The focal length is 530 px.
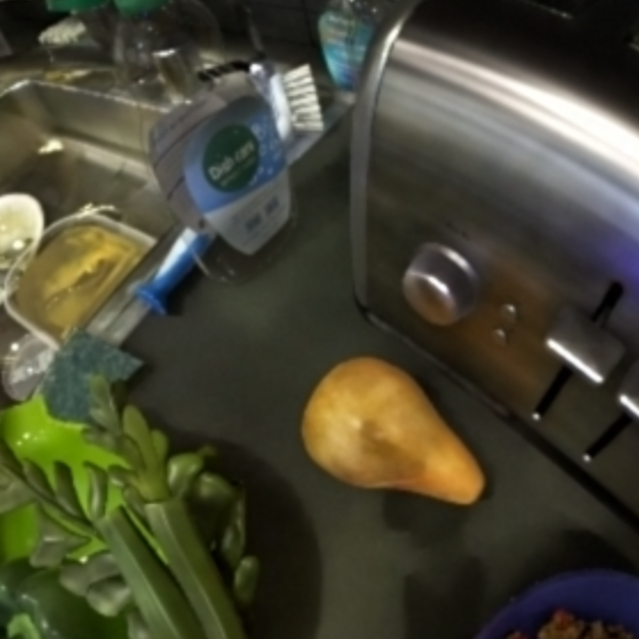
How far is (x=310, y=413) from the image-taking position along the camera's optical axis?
0.889 ft

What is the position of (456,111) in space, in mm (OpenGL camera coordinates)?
(51, 78, -185)

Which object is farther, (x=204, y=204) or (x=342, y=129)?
(x=342, y=129)

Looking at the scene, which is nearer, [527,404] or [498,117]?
[498,117]

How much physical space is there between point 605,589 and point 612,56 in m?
0.24

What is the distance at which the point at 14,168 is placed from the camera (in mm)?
712

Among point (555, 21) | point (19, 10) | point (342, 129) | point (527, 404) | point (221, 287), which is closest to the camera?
point (555, 21)

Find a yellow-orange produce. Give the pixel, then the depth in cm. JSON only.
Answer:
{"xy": [365, 440], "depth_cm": 25.2}

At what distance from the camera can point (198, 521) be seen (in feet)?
0.37

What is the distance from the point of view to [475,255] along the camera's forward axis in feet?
0.71

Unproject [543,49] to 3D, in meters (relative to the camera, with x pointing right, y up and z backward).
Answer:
(0.081, 0.099, -0.166)

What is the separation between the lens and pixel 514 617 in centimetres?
23.5

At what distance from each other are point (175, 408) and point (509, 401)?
0.21m

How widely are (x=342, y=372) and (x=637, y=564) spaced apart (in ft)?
0.69

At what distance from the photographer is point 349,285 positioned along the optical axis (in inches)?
14.64

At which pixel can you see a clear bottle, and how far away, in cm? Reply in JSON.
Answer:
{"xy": [223, 124], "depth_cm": 28.1}

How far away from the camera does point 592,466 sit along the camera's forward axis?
238mm

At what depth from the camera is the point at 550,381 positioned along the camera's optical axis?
228 millimetres

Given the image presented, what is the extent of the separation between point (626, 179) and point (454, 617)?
0.760 feet
